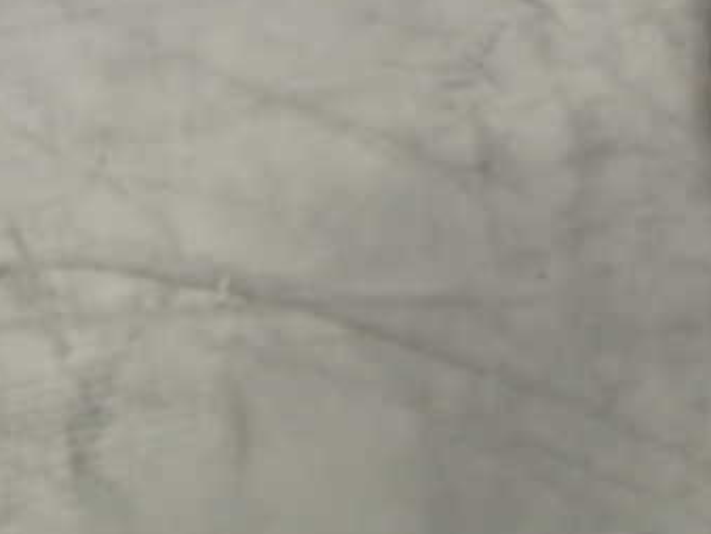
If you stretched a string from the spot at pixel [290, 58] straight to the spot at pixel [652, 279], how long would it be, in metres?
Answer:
about 0.090 m
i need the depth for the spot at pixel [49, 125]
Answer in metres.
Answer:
about 0.271 m
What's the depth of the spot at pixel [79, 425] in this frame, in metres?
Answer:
about 0.277 m
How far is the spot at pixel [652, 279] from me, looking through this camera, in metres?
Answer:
about 0.270 m
